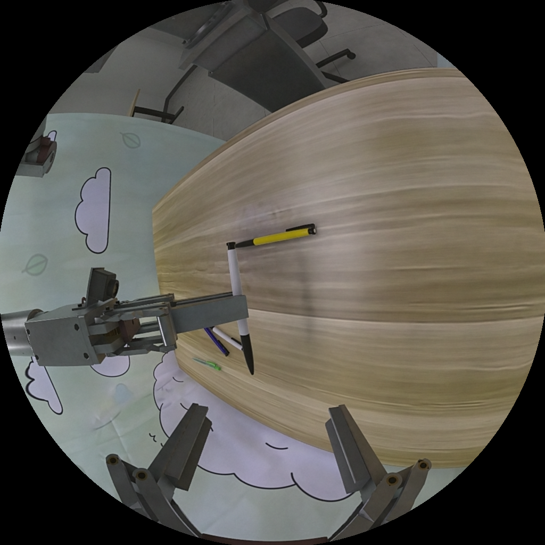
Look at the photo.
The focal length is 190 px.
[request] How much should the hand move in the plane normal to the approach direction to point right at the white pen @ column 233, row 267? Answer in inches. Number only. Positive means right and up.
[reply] -1.3, 4.0
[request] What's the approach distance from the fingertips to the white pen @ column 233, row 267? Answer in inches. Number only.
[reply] 2.2
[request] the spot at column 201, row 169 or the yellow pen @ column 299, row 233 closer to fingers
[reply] yellow pen @ column 299, row 233
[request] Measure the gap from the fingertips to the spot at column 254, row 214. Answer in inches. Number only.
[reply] 9.2
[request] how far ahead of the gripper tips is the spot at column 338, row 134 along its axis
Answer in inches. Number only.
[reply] 2.5
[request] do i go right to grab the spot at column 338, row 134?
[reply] yes
